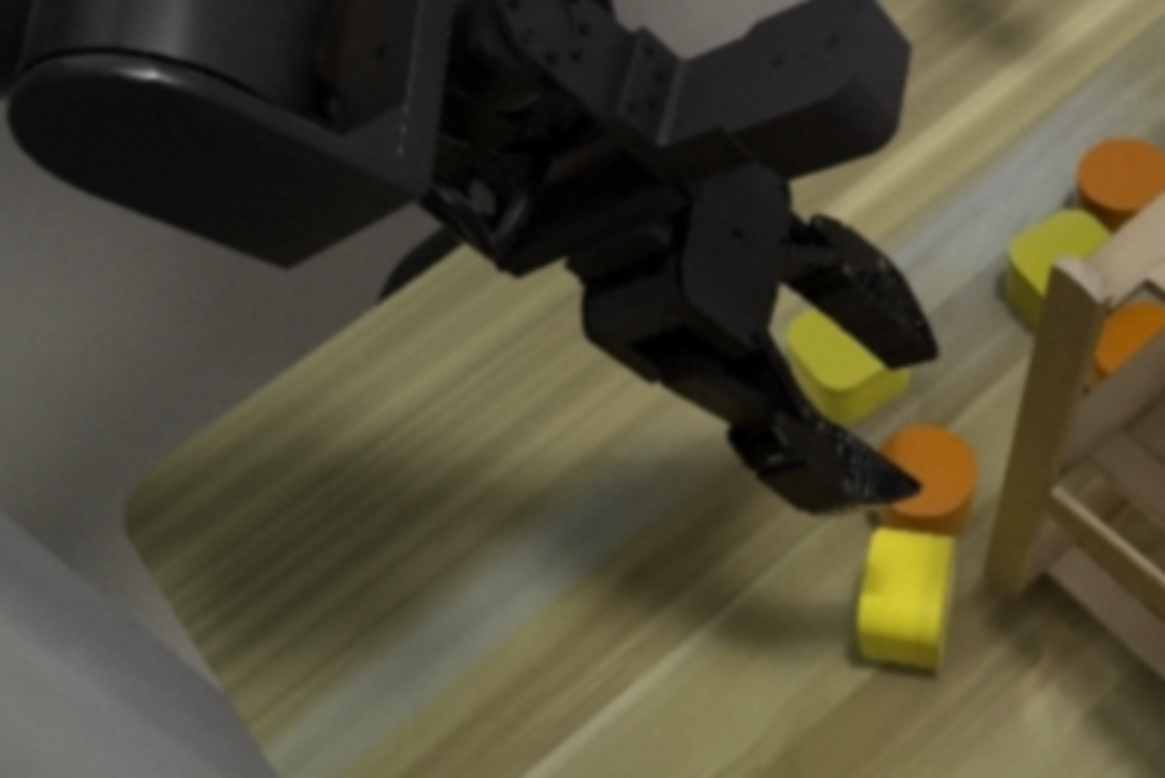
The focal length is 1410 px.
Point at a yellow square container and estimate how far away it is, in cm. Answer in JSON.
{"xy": [883, 578], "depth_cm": 66.1}
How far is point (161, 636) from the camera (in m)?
1.608
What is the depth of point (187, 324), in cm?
184.1
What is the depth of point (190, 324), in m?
1.840
